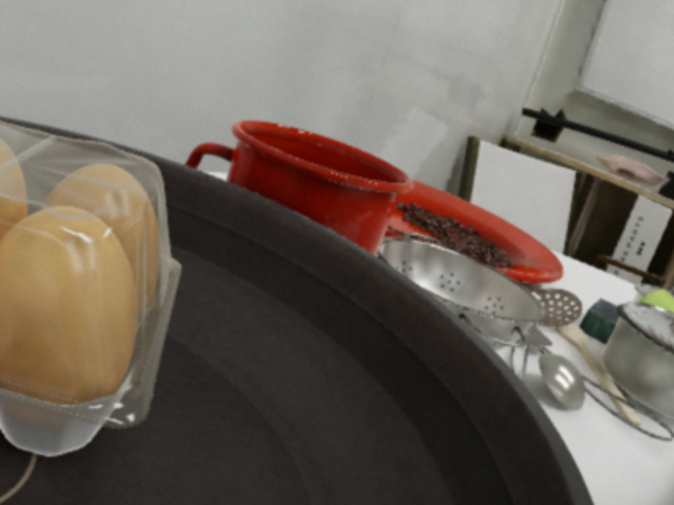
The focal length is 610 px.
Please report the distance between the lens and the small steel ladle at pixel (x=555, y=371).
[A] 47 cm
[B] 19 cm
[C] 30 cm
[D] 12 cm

[C] 30 cm

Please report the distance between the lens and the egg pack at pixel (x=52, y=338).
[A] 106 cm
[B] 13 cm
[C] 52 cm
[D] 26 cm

[B] 13 cm

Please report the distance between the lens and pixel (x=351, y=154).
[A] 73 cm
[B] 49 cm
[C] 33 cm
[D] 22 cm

[C] 33 cm

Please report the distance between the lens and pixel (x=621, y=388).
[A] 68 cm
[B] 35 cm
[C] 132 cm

[B] 35 cm

